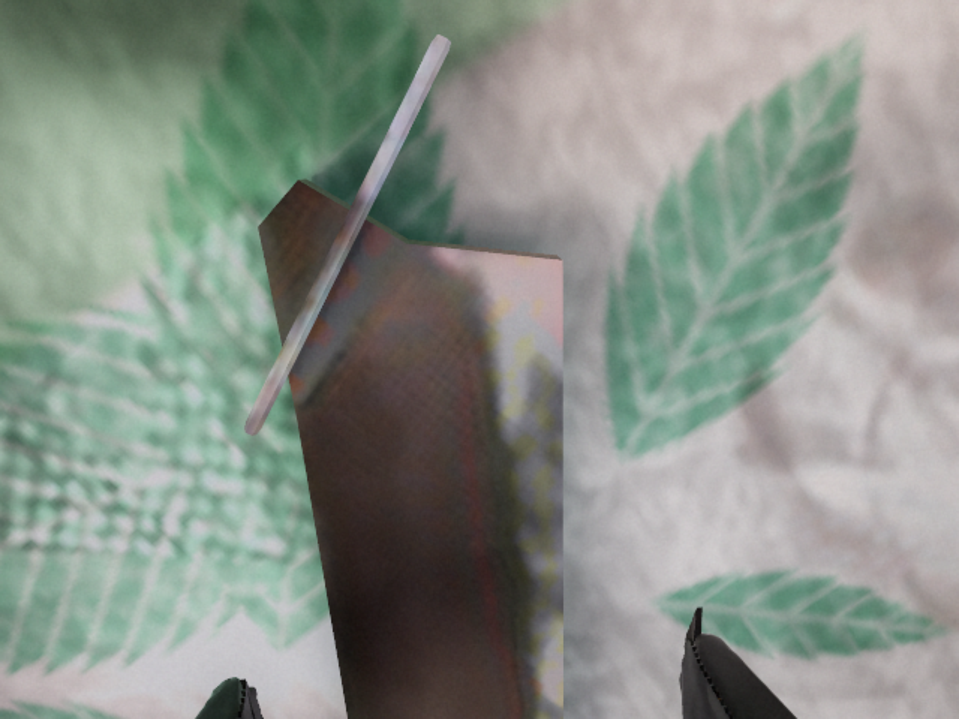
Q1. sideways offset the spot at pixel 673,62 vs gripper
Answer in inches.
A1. Right by 1.1 in

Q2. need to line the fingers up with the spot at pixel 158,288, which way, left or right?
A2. Left

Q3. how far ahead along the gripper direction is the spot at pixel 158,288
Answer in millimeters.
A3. Around 28 mm

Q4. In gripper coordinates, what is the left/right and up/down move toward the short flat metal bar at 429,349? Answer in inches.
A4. Left by 0.2 in, up by 1.6 in

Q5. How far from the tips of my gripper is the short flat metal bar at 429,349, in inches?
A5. Around 1.8 in

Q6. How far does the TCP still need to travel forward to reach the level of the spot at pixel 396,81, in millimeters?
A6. Around 34 mm

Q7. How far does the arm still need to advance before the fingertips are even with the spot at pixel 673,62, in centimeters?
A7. Around 3.5 cm

